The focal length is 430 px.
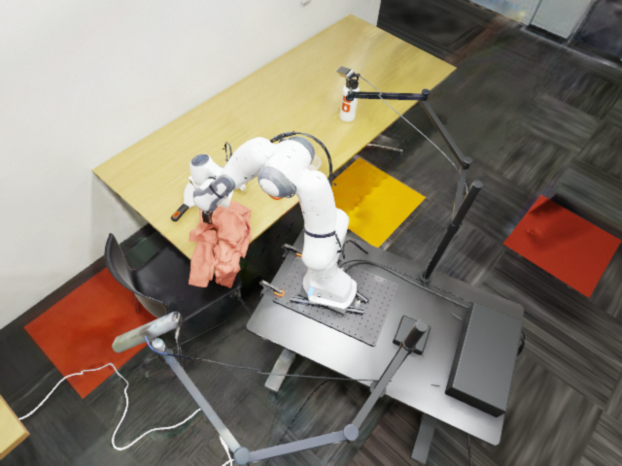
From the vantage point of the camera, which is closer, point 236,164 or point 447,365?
point 236,164

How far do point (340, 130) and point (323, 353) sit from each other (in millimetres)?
1332

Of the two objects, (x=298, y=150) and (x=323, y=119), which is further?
(x=323, y=119)

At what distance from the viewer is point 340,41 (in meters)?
2.97

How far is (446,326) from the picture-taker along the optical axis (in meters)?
1.76

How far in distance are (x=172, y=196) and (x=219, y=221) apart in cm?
37.0

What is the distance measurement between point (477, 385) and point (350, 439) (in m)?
0.73

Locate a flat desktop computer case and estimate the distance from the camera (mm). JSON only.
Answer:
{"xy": [494, 349], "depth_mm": 1628}

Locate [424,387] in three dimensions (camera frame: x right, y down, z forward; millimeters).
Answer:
(426, 583, 1617)

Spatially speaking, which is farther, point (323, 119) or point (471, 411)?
point (323, 119)

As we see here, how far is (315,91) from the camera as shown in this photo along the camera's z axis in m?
2.65

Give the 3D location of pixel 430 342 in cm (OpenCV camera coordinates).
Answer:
(47.7, 43.8, 172.2)

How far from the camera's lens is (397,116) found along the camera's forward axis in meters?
2.56

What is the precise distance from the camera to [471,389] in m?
1.54

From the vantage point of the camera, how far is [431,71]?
111.39 inches

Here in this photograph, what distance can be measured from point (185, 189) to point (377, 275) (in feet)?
3.38

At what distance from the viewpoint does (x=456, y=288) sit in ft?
6.13

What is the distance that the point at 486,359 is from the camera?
160.2 centimetres

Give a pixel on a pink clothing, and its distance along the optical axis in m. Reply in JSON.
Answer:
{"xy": [202, 261], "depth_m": 1.903}
